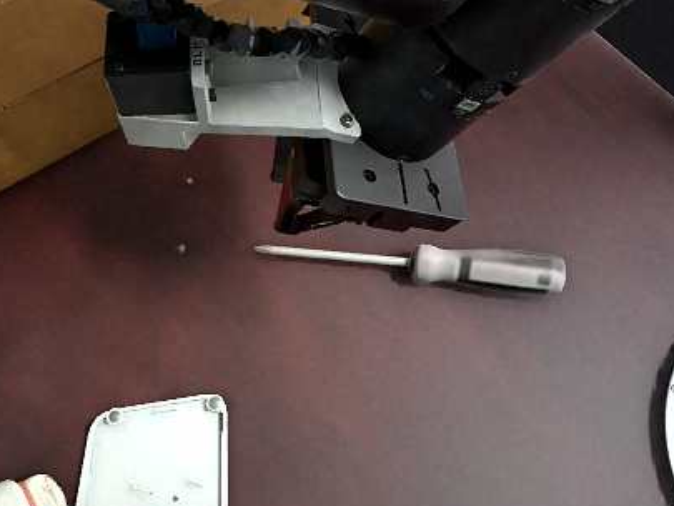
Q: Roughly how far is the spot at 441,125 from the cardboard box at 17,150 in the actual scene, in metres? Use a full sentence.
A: The Euclidean distance from the spot at 441,125 to the cardboard box at 17,150 measures 0.279 m.
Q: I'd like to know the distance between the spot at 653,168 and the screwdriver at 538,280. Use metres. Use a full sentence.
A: Measured point to point, the spot at 653,168 and the screwdriver at 538,280 are 0.136 m apart.
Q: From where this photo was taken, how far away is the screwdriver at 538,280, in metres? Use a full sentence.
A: In camera coordinates, the screwdriver at 538,280 has a depth of 0.383 m.
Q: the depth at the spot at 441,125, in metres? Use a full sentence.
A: Seen from the camera, the spot at 441,125 lies at a depth of 0.244 m.
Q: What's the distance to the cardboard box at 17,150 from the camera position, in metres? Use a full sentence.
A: The depth of the cardboard box at 17,150 is 0.394 m.
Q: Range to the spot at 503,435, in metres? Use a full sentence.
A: The camera's distance to the spot at 503,435 comes out to 0.368 m.
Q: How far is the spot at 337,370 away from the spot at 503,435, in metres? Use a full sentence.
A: The spot at 337,370 and the spot at 503,435 are 0.097 m apart.
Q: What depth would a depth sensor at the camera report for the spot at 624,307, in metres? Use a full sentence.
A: The distance between the lens and the spot at 624,307 is 0.404 m.
